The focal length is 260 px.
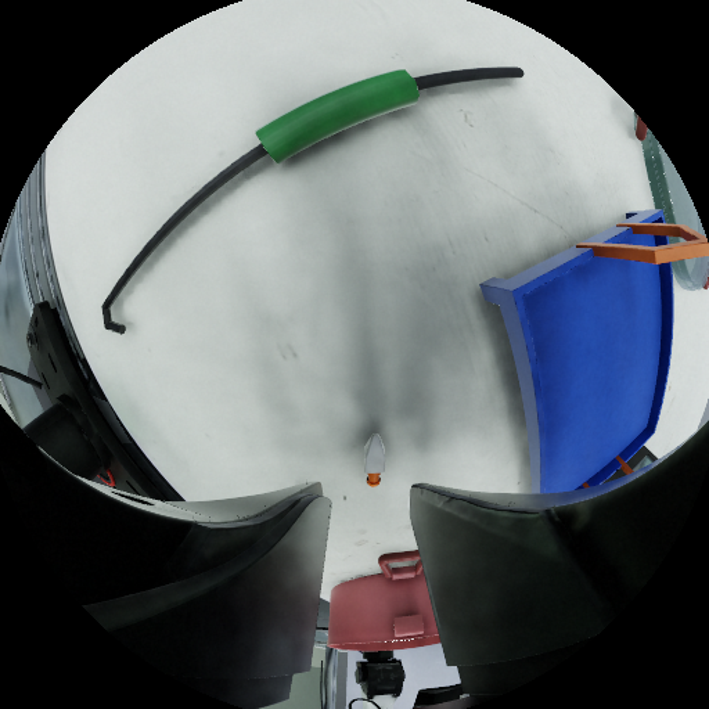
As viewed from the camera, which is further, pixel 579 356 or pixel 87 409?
pixel 87 409

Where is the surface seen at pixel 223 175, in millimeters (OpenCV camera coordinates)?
(-45, -62, 65)

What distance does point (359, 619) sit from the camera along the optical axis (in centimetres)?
12.5

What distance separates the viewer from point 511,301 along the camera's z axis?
0.07 metres

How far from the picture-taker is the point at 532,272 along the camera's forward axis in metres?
0.07

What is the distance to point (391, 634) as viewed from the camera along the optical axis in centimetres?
10.4

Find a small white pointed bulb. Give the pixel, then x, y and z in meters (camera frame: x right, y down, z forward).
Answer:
(370, 460), at (0.007, 0.046, 0.104)

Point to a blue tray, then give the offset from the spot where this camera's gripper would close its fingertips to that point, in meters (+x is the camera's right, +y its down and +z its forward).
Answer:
[578,316], offset (0.081, -0.060, -0.013)

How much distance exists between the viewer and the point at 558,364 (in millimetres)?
79

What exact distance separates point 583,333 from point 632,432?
12.0 centimetres

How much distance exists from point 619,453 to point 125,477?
1.169 ft

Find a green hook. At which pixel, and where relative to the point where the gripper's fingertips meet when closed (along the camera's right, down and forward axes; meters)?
(301, 129), offset (-0.023, -0.116, -0.027)

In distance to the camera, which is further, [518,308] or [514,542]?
[518,308]

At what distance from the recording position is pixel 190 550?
0.047 feet

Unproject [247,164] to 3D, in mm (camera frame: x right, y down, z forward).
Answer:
(-37, -65, 65)

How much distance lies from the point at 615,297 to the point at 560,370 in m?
0.05

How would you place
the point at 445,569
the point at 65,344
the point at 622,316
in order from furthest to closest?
the point at 65,344 > the point at 622,316 > the point at 445,569

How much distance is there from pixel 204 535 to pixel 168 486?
0.19 meters

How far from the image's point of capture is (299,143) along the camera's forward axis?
6.2 cm

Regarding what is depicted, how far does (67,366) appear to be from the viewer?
9.3 cm
